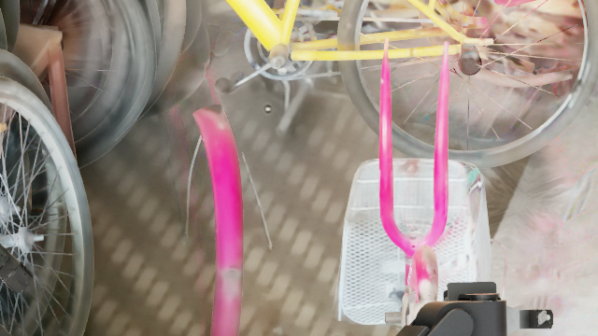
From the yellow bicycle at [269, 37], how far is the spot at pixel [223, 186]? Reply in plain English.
About 0.52 m apart.
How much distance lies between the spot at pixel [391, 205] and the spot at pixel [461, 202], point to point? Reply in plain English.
About 0.19 m apart.
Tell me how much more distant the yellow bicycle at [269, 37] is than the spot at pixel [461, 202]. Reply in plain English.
The gap is 0.66 m.
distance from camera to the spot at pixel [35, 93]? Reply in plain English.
Estimated at 3.64 m.
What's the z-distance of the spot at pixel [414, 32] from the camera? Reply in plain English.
Approximately 4.06 m.
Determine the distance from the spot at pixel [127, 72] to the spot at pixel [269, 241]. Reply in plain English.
My estimate is 0.48 m.
